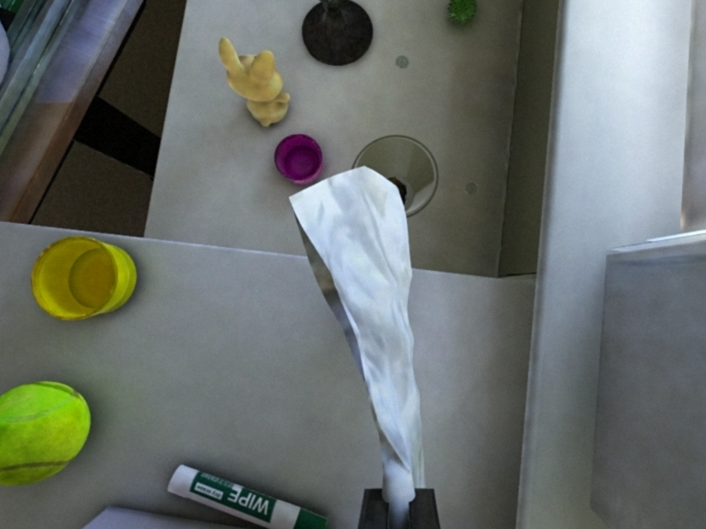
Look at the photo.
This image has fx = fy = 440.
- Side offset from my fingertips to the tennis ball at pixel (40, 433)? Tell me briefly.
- Something like 225 millimeters to the left.
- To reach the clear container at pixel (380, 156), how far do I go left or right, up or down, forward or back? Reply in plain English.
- Estimate: 14 millimeters to the left, 220 millimeters up and 361 millimeters forward.
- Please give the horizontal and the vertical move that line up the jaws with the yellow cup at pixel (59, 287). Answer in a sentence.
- Translate 248 millimeters to the left and 69 millimeters up.
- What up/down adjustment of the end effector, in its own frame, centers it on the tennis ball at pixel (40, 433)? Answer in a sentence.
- The up/down move of the end effector in its own frame that lines it up with the tennis ball at pixel (40, 433) is 24 millimeters down.
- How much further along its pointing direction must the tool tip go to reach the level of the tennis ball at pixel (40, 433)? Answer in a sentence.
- That'd be 156 millimeters.
